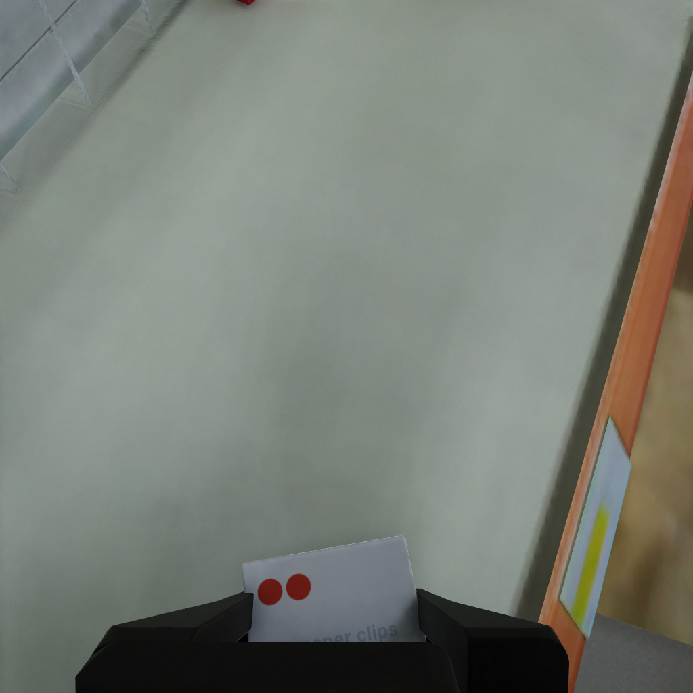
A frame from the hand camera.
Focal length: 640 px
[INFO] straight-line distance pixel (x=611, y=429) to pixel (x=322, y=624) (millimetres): 153
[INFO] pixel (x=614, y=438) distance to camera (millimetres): 271
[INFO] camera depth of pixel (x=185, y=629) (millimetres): 129
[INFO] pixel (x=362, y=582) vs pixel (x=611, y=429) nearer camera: pixel (x=362, y=582)
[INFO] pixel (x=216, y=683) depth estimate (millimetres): 117
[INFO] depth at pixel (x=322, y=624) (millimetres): 185
